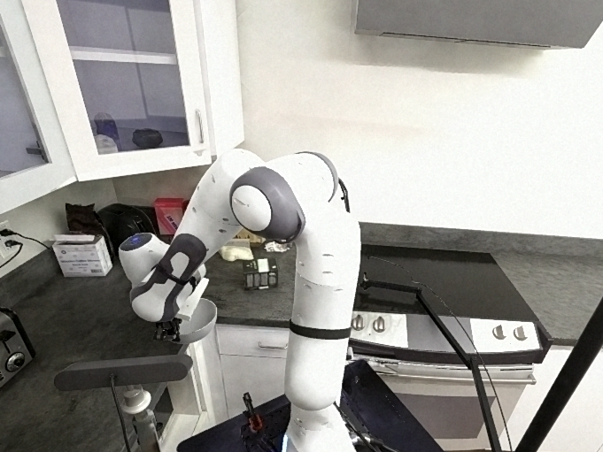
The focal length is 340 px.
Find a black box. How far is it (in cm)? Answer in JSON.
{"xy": [265, 268], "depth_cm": 129.7}
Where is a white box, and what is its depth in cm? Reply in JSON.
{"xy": [85, 257], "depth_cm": 127.5}
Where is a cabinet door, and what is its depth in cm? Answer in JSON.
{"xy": [158, 94], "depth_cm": 100.5}
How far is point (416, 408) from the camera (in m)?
1.32
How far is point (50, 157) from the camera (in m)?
0.86
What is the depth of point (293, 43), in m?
1.34
